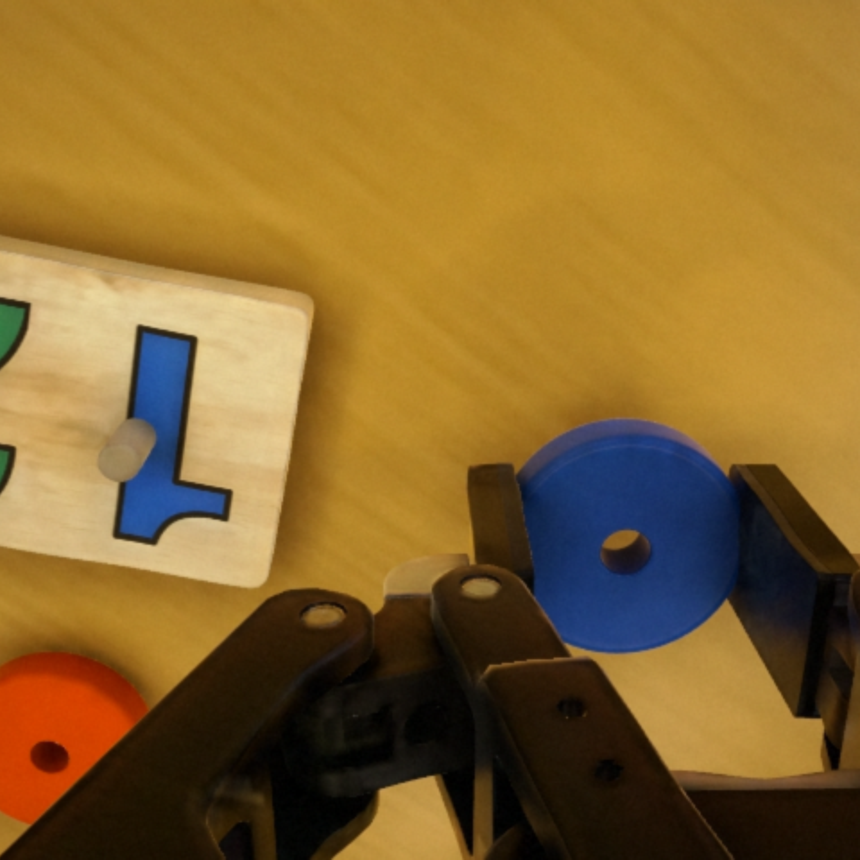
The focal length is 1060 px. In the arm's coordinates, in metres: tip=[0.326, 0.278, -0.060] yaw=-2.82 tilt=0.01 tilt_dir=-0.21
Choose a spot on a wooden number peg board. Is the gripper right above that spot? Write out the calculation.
Wooden number peg board: at (197, 395)
Spot straight below the gripper: (590, 452)
Error right in the picture ≈ -0.068 m
Error up in the picture ≈ 0.016 m
Picture right, in the arm's axes = (cos(yaw), sin(yaw)) = (cos(-2.82), sin(-2.82)) = (-0.949, -0.316)
Picture up, in the arm's axes = (-sin(yaw), cos(yaw)) = (0.316, -0.949)
Move = error right × picture right + error up × picture up = -0.068 × (-0.949, -0.316) + 0.016 × (0.316, -0.949) = (0.070, 0.006) m
Goal = tip + move = (0.326, 0.278) + (0.070, 0.006) = (0.396, 0.284) m
Length of the move = √(0.070² + 0.006²) = 0.070 m
Lined up (within 0.02 m)? 0.070 ≥ 0.02, so no
